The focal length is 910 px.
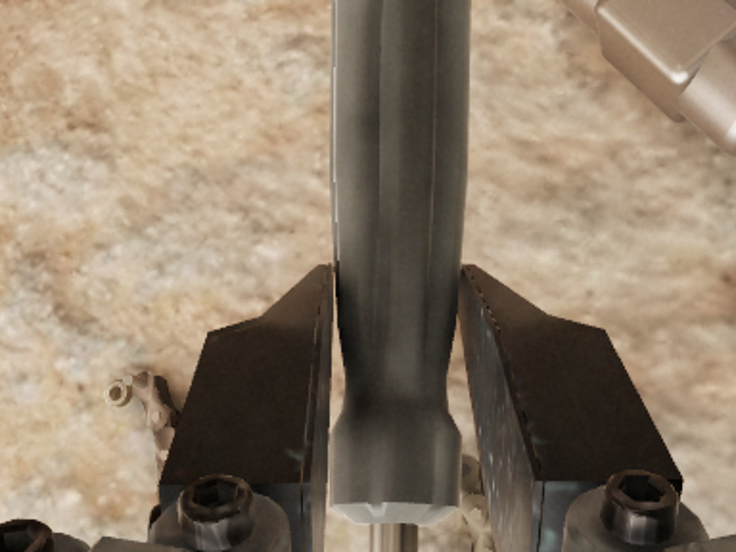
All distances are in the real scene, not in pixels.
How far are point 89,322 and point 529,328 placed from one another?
25.0cm

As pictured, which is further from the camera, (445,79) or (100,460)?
(100,460)

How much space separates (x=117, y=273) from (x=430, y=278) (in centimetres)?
22.5

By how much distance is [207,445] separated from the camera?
0.251 ft

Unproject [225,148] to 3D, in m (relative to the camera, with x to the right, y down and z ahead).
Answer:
(-0.051, -0.045, 0.325)

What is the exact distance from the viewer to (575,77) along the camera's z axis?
0.291 m

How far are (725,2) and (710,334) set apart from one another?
3.63 inches

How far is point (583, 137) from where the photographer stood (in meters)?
0.284

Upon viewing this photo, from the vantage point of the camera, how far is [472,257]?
284 mm

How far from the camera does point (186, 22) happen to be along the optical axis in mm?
348

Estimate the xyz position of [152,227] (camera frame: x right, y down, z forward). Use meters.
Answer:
(-0.076, -0.017, 0.323)

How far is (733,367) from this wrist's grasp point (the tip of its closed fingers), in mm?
155

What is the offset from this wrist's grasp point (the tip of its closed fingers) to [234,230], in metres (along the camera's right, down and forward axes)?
(-0.050, -0.016, 0.182)

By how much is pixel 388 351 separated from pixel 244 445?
0.127 feet

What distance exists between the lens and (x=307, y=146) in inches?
12.41

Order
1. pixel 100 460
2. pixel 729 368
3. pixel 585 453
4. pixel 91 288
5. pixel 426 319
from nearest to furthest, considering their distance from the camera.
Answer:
pixel 585 453 < pixel 426 319 < pixel 729 368 < pixel 100 460 < pixel 91 288

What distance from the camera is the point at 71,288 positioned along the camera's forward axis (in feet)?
1.066

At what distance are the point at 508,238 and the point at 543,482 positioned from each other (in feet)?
0.701

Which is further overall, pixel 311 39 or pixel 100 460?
pixel 311 39

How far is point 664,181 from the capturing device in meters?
0.271

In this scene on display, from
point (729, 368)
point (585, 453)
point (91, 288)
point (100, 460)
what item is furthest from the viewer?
point (91, 288)

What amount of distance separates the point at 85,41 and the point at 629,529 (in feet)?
1.119

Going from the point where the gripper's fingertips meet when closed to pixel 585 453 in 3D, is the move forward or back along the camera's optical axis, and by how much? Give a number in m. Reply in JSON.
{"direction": "back", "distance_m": 0.056}

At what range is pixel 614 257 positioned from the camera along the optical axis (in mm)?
269

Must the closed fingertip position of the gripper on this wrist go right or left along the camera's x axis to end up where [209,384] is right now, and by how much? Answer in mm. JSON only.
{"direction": "left", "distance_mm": 19}

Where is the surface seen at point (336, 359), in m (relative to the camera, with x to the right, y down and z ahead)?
(-0.010, 0.026, 0.288)

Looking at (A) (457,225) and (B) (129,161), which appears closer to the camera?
(A) (457,225)
